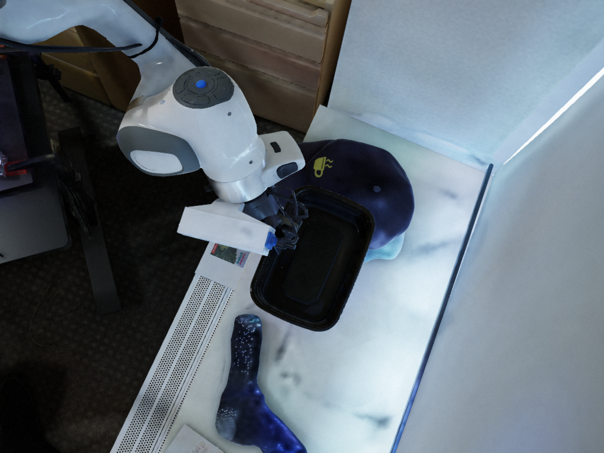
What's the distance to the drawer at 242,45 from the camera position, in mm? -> Looks like 1622 millimetres.
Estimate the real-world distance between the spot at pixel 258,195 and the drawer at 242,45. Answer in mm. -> About 895 millimetres apart.
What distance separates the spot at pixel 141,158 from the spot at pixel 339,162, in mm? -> My estimate is 440 millimetres.
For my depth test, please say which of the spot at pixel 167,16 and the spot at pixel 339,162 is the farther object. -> The spot at pixel 167,16 is further away.
